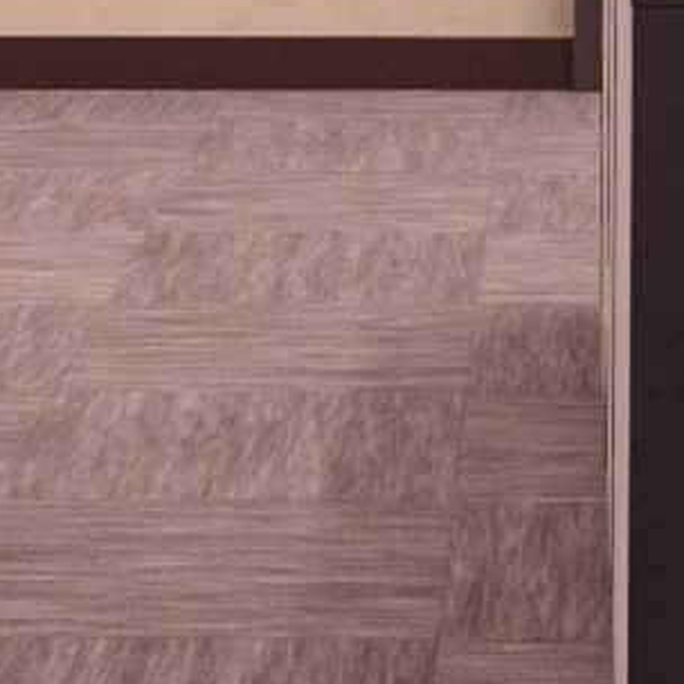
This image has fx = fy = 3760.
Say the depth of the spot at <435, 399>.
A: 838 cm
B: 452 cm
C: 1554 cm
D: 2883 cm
B
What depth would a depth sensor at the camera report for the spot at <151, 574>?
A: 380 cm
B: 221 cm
A
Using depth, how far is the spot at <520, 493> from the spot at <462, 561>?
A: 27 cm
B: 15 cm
A
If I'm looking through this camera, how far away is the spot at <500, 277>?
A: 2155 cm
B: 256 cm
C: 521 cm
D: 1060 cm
C
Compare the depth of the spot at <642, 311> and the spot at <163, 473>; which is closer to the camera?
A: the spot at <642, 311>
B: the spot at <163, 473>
A
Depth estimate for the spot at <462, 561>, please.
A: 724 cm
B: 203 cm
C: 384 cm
C
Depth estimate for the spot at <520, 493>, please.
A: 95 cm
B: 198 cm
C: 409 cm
C
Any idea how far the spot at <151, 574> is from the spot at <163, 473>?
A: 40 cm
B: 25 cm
A
